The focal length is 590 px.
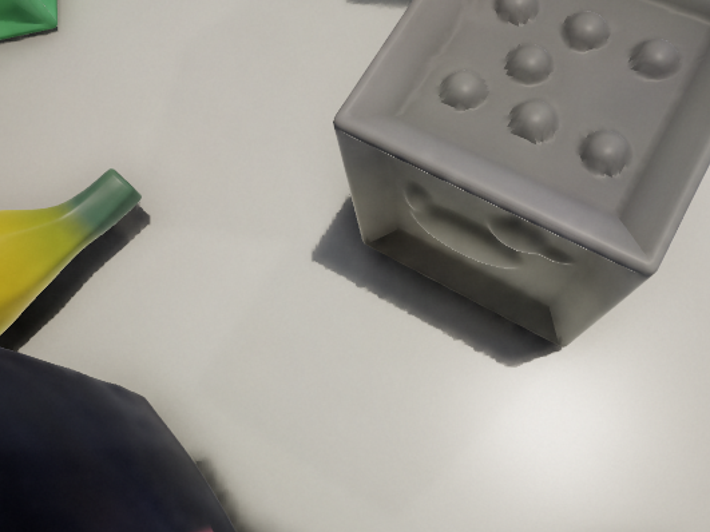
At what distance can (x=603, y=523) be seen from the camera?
120 mm

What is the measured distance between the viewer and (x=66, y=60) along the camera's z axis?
0.17 m

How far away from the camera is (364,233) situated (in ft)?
0.45

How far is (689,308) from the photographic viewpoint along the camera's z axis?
0.13 metres

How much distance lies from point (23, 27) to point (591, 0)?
159 mm

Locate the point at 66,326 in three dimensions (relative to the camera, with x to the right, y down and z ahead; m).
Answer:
(-0.072, 0.015, 0.147)

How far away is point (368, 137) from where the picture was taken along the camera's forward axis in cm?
9.4

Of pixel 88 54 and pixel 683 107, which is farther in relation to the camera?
pixel 88 54

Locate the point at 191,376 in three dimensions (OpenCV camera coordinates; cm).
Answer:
(-3.9, 2.6, 13.9)

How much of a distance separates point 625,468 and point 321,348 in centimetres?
7.1

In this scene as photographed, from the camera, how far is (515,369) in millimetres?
132

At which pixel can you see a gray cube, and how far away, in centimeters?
(580,115), 9.5 centimeters

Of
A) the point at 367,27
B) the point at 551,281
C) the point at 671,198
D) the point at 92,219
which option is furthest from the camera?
the point at 367,27

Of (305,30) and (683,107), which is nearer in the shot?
(683,107)

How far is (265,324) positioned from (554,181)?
0.08m

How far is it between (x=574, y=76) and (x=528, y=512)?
8.6cm

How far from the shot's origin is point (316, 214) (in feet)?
0.49

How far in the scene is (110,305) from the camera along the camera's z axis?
5.81 inches
